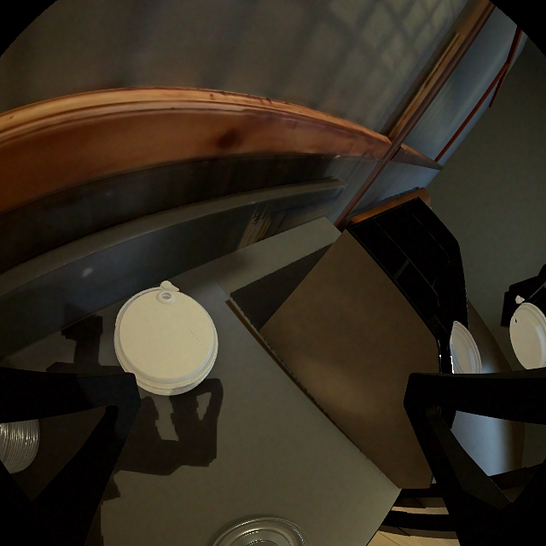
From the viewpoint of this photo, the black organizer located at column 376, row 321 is 14.6 cm away.
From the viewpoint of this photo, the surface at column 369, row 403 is 17.2 cm away.
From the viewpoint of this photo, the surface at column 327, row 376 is 19.9 cm away.
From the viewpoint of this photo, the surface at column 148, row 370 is 14.8 cm away.
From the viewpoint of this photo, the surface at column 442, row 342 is 21.4 cm away.
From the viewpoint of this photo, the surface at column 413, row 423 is 6.3 cm away.
